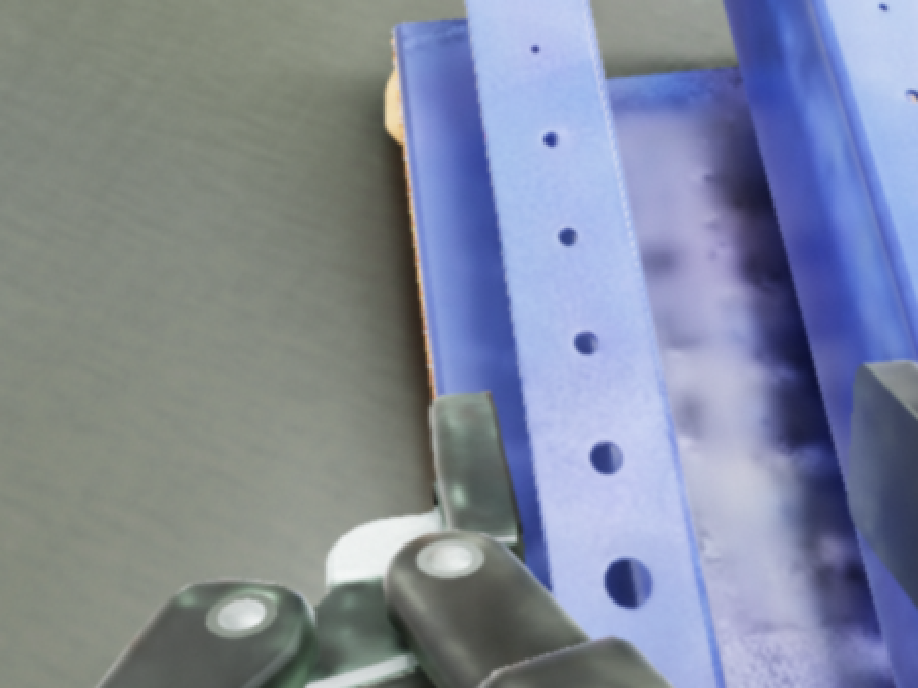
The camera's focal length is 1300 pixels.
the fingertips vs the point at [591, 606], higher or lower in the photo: higher
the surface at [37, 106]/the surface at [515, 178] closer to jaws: the surface at [515, 178]
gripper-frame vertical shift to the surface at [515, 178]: up: 0.5 inches
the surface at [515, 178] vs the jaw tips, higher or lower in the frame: higher
